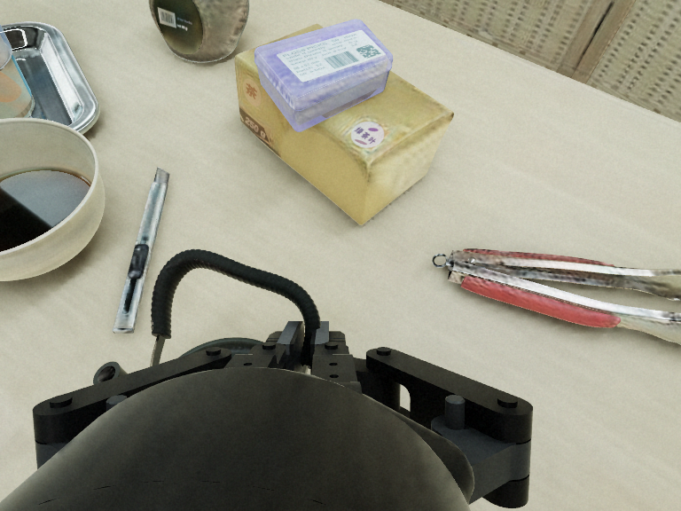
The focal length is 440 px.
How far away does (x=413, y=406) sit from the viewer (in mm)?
131

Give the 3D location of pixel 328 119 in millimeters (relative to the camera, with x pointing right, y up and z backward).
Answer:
(-9, 98, -319)

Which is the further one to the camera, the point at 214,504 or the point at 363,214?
the point at 363,214

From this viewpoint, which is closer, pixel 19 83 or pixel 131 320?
pixel 131 320

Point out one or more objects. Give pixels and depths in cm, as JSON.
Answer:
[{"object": "silver utility knife", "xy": [129, 295], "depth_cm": 29.6}, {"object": "black teapot", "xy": [163, 302], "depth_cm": 19.4}]

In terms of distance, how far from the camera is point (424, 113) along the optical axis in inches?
13.04

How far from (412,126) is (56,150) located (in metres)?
0.260

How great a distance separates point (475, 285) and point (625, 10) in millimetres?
810

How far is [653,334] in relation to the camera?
0.307 metres

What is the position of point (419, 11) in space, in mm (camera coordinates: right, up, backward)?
(194, 596, -1080)

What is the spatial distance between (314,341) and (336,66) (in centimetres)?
21.5

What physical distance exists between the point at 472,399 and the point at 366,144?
224 mm

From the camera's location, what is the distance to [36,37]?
0.442 meters

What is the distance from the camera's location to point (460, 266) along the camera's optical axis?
317 mm

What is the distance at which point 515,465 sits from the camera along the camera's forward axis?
107 mm

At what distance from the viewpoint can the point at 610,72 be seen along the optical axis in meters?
0.883

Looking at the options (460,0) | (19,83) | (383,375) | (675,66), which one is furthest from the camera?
(460,0)

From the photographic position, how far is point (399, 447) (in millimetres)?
58
